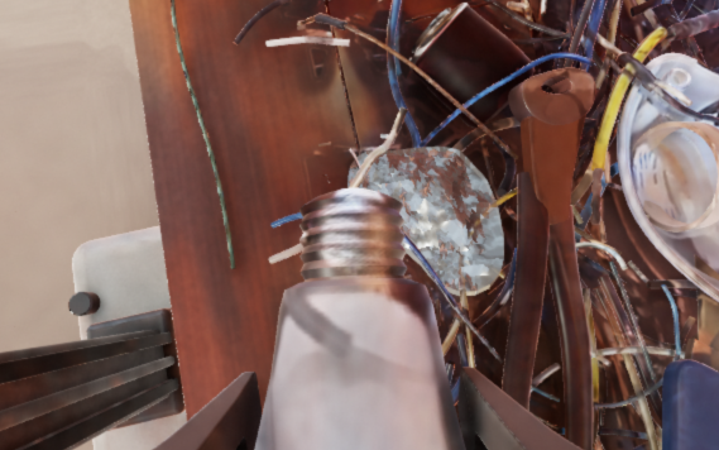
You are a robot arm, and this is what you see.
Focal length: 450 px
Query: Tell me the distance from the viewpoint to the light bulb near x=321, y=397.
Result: 8.8 cm
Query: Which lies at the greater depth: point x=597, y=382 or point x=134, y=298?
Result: Point x=134, y=298
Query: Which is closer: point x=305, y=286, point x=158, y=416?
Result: Point x=305, y=286
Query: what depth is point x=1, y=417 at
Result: 32.2 cm
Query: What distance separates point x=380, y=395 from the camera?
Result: 8.7 cm
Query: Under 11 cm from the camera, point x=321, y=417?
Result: Yes
